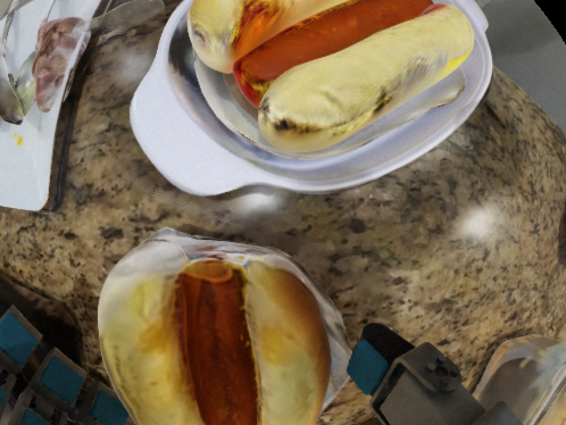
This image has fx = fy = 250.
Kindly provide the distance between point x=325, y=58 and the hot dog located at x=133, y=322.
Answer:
11.6cm.
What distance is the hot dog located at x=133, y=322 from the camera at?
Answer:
7.1cm.
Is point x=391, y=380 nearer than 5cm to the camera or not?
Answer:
No.
